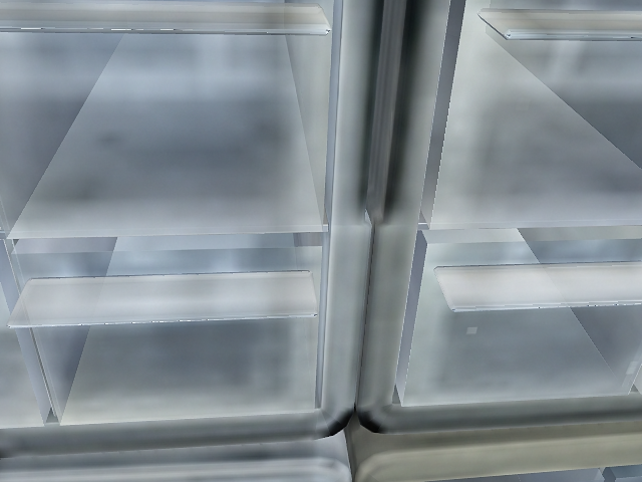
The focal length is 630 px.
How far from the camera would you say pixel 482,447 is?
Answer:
172 millimetres
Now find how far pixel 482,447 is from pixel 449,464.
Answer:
10 millimetres
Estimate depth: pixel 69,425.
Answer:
157 millimetres
